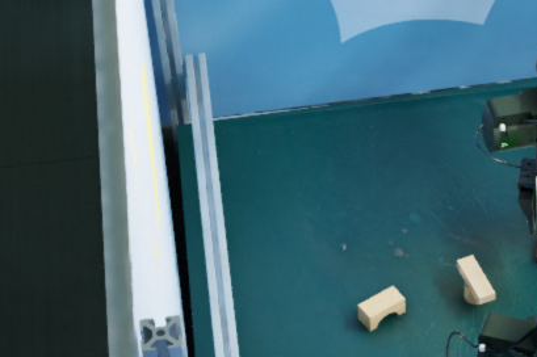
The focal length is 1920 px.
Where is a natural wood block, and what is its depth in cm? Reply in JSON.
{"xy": [479, 278], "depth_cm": 258.1}
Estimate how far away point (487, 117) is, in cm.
252.5
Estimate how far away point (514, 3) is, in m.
2.862
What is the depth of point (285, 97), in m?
2.941
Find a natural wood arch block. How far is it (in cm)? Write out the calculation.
Position in the image: (372, 316)
Edges: (360, 320), (402, 296)
Size in the image = sqrt((402 - 360)^2 + (320 - 296)^2) = 48 px
True size ≈ 6.5 cm
Distance = focal length * true size / size in the image = 1920 * 6.5 / 48 = 260.0 cm
